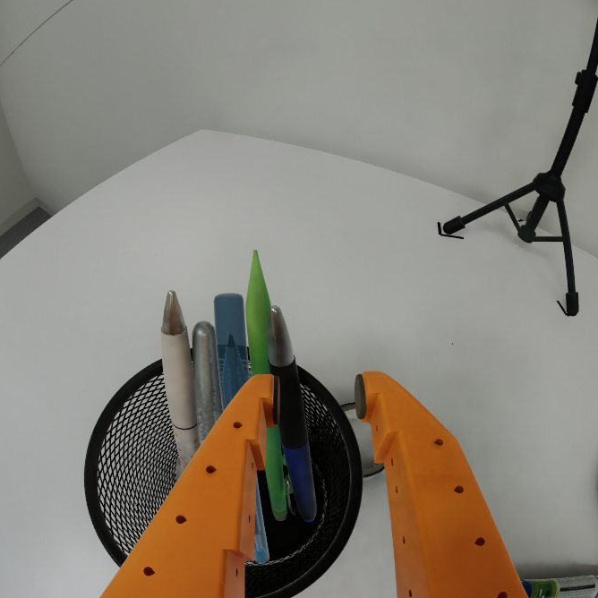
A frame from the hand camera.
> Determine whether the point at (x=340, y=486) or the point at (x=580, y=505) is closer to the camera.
The point at (x=340, y=486)
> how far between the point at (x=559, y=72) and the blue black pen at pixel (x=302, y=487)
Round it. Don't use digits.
Forty-six centimetres
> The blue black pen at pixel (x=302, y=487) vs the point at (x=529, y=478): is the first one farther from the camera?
No
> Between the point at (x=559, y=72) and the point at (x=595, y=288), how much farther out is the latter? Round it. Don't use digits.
Seven centimetres
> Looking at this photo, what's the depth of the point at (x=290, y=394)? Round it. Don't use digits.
Nine centimetres
